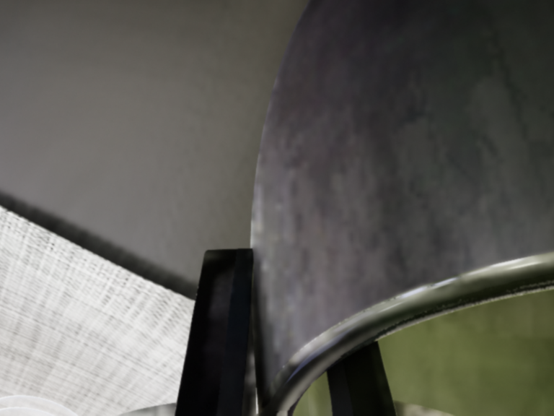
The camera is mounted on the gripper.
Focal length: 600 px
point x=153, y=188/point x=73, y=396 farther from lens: Point x=73, y=396
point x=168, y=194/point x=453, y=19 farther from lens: Point x=168, y=194
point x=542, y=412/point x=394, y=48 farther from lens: Point x=542, y=412
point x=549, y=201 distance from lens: 5 centimeters
